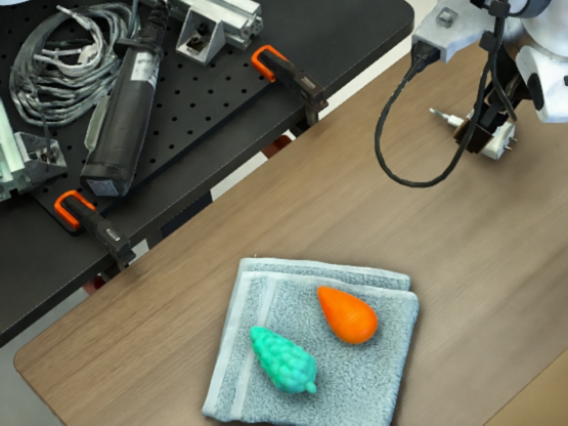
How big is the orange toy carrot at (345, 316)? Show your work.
True size ≈ 6.0 cm
Opposite edges: (320, 304), (374, 331)
Apparent size = √((374 − 320)² + (331 − 304)²) = 60 px
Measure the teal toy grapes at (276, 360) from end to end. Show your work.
True size ≈ 7.0 cm
Opposite edges: (251, 345), (313, 382)
Apparent size = √((313 − 251)² + (382 − 345)²) = 72 px
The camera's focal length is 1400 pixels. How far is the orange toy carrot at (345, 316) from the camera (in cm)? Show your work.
Distance = focal length × true size / apparent size = 1400 × 6.0 / 60 = 140.0 cm
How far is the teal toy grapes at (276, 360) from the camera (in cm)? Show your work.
Distance = focal length × true size / apparent size = 1400 × 7.0 / 72 = 136.1 cm
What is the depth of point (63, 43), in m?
1.531
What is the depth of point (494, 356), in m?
1.328
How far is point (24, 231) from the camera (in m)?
1.423
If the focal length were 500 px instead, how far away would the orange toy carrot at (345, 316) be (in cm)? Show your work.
Distance = focal length × true size / apparent size = 500 × 6.0 / 60 = 50.0 cm
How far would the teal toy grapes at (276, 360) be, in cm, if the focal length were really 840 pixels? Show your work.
Distance = focal length × true size / apparent size = 840 × 7.0 / 72 = 81.7 cm
